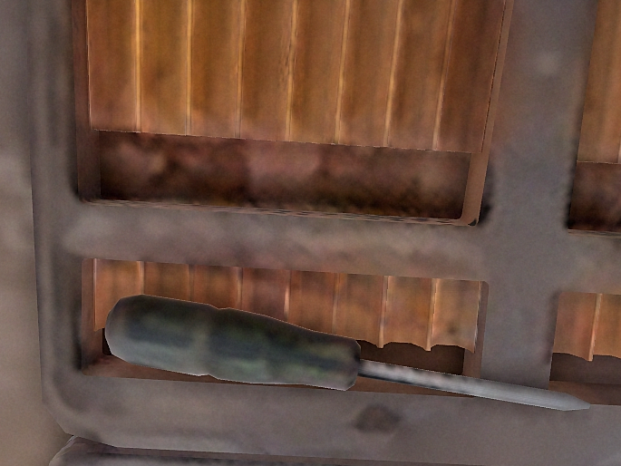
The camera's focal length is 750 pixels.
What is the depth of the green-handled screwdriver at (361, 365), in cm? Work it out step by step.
Actual span ≈ 13.4 cm
Edge pixels: (105, 323), (590, 404)
Span in the image = √((590 - 105)² + (404 - 323)²) = 492 px
Depth = focal length × actual span / span in the image = 750 × 13.4 / 492 = 20.4 cm
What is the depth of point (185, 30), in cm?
20.1
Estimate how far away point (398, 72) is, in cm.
20.4
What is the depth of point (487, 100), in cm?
20.1
